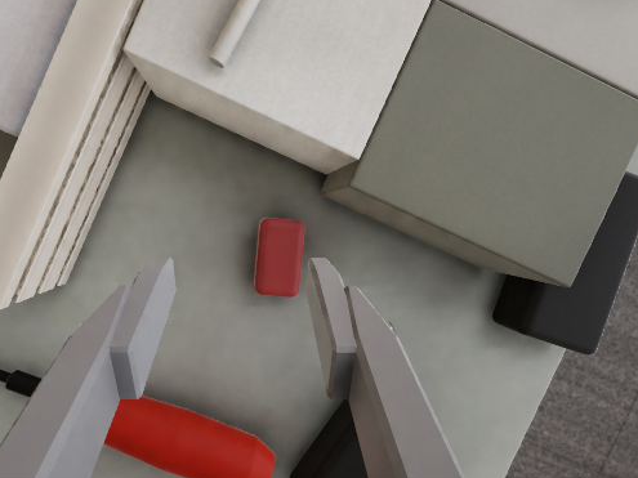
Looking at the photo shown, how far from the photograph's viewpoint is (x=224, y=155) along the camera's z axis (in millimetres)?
241

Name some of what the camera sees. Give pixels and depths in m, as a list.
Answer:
- red screwdriver [201,458]: 0.215 m
- red box [284,248]: 0.222 m
- grey box [480,141]: 0.199 m

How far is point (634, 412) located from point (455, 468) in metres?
0.993

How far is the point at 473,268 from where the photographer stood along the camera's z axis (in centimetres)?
27.9

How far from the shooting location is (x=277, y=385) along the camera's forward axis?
0.257m

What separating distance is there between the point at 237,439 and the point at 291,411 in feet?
0.144

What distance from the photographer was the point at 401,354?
97 mm

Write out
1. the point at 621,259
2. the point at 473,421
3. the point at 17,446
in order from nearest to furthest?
the point at 17,446, the point at 621,259, the point at 473,421

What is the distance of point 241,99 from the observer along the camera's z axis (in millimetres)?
174

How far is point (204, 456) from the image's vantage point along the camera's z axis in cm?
21.5

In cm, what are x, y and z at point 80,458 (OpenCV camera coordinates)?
(-4.9, 4.5, 7.4)

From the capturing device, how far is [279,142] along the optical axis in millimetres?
218

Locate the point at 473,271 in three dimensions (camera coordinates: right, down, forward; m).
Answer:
(0.097, 0.021, 0.279)

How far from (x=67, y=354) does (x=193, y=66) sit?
0.135 metres

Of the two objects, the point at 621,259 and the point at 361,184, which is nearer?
the point at 361,184

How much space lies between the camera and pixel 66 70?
0.157 metres

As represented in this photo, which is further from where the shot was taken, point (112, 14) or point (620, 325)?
point (620, 325)

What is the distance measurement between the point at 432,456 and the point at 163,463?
195 millimetres
